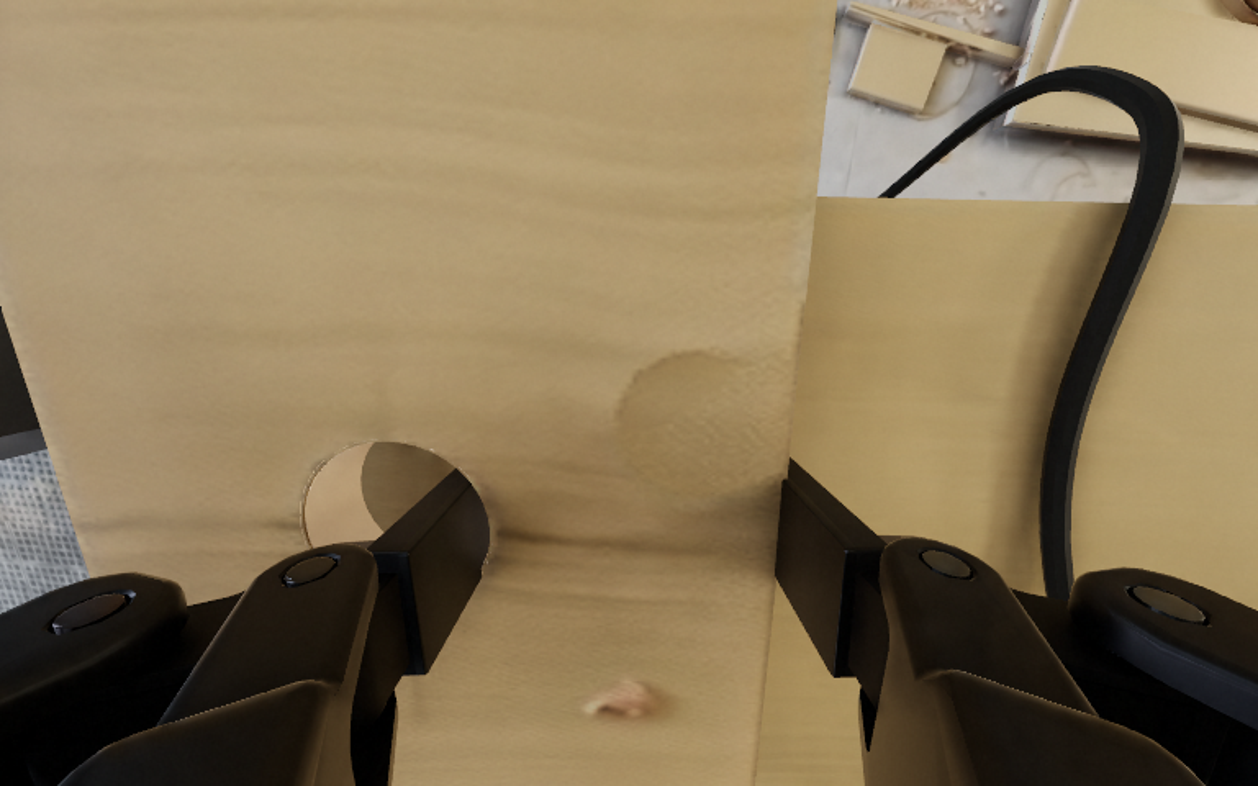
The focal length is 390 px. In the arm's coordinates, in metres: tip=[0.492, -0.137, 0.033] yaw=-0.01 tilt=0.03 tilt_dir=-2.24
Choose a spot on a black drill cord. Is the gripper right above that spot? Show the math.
Black drill cord: pixel (1144, 234)
Where the gripper would land: (630, 436)
Gap right in the image ≈ 0.141 m
Gap up in the image ≈ 0.062 m
Image right, in the arm's axes = (cos(yaw), sin(yaw)) = (cos(-0.01), sin(-0.01)) = (1.000, -0.010)
Image up, in the arm's axes = (-sin(yaw), cos(yaw)) = (0.010, 1.000)
Move = gap right * image right + gap up * image up = 0.141 * (1.000, -0.010) + 0.062 * (0.010, 1.000) = (0.142, 0.061) m
New position = tip + move = (0.492, -0.137) + (0.142, 0.061) = (0.634, -0.076) m
Distance to move = sqrt(0.142^2 + 0.061^2) = 0.155 m
Lined up (within 0.02 m)? 0.155 >= 0.02, so no
